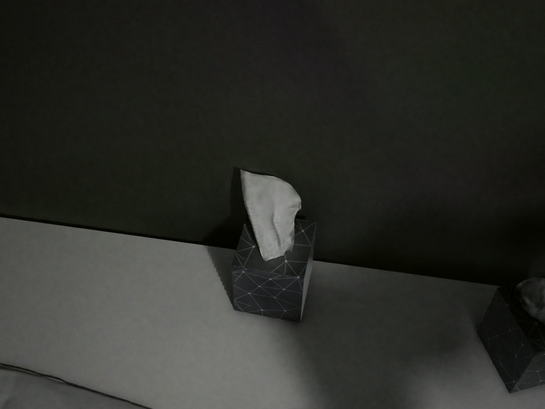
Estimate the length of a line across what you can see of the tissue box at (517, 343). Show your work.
Actual size: about 15.0 cm
Edge pixels: (492, 296), (540, 385)
Apparent size = sqrt((540 - 492)^2 + (385 - 296)^2) = 101 px
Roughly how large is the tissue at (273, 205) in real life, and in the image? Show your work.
Actual size: about 11.7 cm
Edge pixels: (263, 175), (288, 250)
Apparent size = sqrt((288 - 263)^2 + (250 - 175)^2) = 79 px
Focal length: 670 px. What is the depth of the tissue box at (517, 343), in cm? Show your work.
Depth = focal length * actual size / apparent size = 670 * 15.0 / 101 = 99.5 cm
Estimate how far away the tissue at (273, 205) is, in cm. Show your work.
Depth = focal length * actual size / apparent size = 670 * 11.7 / 79 = 99.2 cm
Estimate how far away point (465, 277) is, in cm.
112.9
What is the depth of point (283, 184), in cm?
99.6
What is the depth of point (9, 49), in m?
0.92
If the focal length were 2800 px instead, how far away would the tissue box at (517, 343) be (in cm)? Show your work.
Depth = focal length * actual size / apparent size = 2800 * 15.0 / 101 = 415.8 cm
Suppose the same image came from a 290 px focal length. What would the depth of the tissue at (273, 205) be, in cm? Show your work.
Depth = focal length * actual size / apparent size = 290 * 11.7 / 79 = 42.9 cm
